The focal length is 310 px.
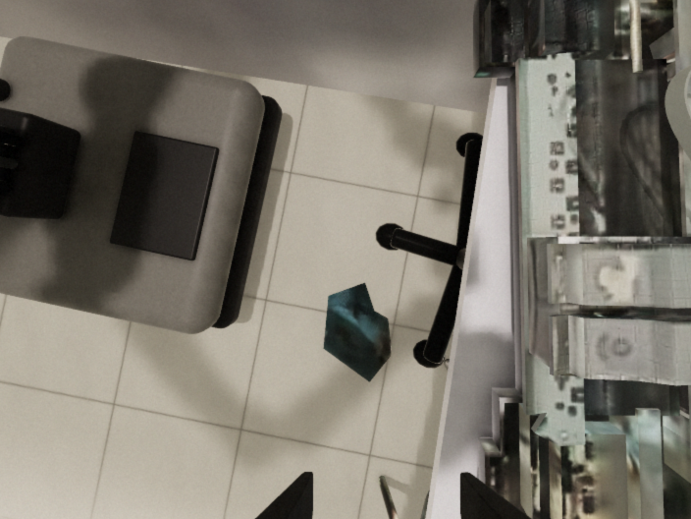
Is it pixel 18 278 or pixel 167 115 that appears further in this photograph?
pixel 18 278

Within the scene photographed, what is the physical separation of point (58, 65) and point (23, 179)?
0.749 ft

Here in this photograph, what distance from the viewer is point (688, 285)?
0.149 meters

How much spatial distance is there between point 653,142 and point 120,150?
2.347 ft

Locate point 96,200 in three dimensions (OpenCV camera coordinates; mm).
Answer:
(-423, -116, 572)

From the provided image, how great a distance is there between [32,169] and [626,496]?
31.29 inches

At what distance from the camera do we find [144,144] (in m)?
0.547

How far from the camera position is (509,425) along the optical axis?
0.808ft

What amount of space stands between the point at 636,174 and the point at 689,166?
0.027m

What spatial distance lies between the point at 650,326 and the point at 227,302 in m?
0.638

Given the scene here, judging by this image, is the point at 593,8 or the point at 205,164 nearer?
the point at 593,8

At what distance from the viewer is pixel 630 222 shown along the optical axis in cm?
20.1

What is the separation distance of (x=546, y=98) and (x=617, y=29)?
0.106m

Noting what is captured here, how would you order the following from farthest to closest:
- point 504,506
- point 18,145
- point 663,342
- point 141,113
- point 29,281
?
point 29,281, point 141,113, point 18,145, point 663,342, point 504,506

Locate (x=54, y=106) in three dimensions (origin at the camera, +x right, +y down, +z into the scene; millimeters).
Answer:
(-501, -279, 564)

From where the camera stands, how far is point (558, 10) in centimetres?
19.5

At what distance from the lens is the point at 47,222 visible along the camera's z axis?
1.917 feet

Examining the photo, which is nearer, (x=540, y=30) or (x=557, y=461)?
(x=540, y=30)

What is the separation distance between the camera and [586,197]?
0.665 ft

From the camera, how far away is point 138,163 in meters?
0.551

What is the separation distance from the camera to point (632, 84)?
7.58 inches

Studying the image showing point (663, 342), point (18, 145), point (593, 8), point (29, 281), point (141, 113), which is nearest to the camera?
point (663, 342)

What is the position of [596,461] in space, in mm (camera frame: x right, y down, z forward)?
(182, 139, 225)
